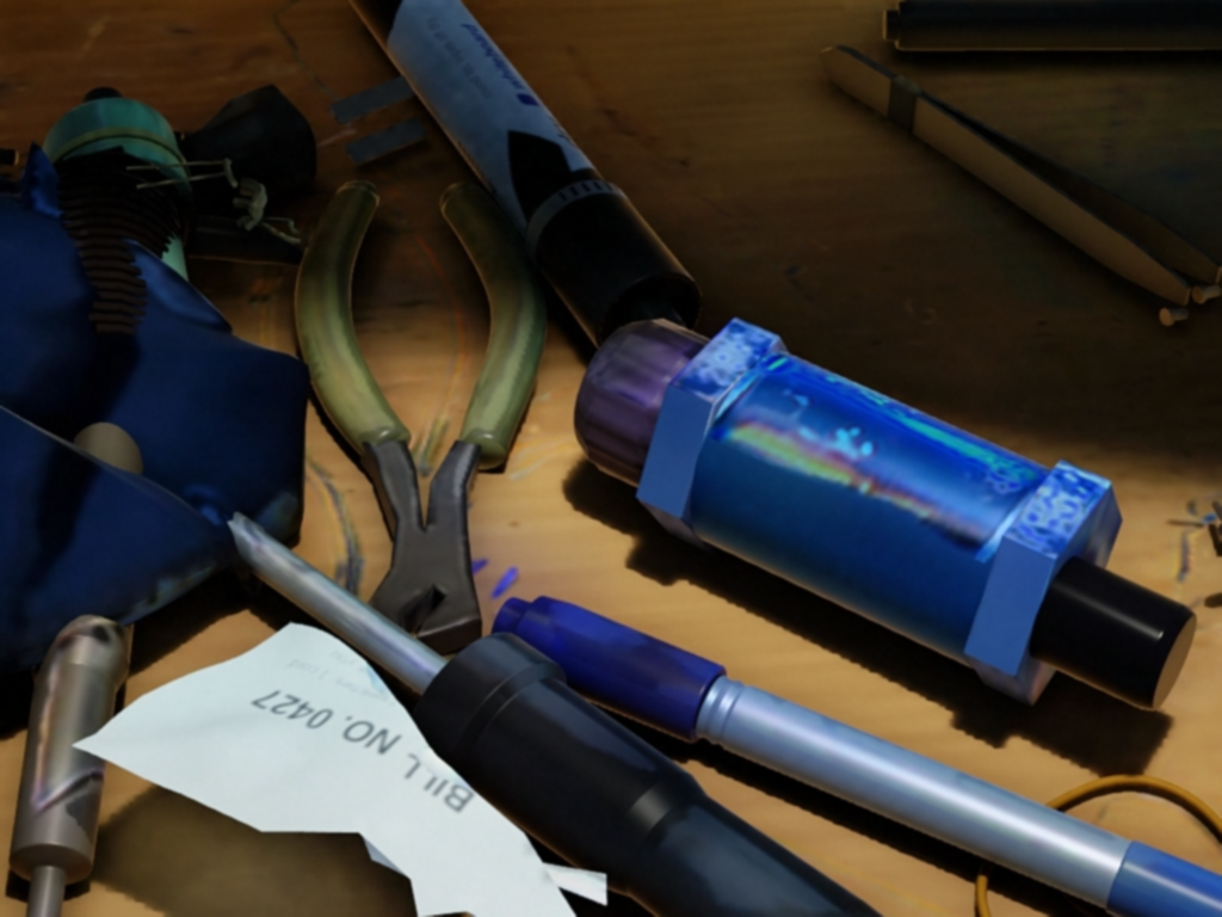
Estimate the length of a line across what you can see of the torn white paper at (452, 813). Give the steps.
Real size ≈ 6.9 cm
Endpoints: (178, 679), (606, 889)
Size in pixels = √((606 − 178)² + (889 − 679)²) = 477 px
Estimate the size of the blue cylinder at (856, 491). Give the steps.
Real size ≈ 10.5 cm
Endpoints: (589, 363), (1189, 650)
Size in pixels = √((1189 − 589)² + (650 − 363)²) = 665 px
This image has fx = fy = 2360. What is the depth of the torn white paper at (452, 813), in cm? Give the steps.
Distance = focal length × real size / size in pixels = 2360 × 6.9 / 477 = 34.1 cm
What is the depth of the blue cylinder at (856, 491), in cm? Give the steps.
Distance = focal length × real size / size in pixels = 2360 × 10.5 / 665 = 37.3 cm
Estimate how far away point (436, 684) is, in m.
0.344
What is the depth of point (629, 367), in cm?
38.0
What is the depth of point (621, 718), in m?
0.366
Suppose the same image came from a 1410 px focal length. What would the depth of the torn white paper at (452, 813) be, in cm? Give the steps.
Distance = focal length × real size / size in pixels = 1410 × 6.9 / 477 = 20.4 cm
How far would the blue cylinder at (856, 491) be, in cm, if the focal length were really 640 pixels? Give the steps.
Distance = focal length × real size / size in pixels = 640 × 10.5 / 665 = 10.1 cm
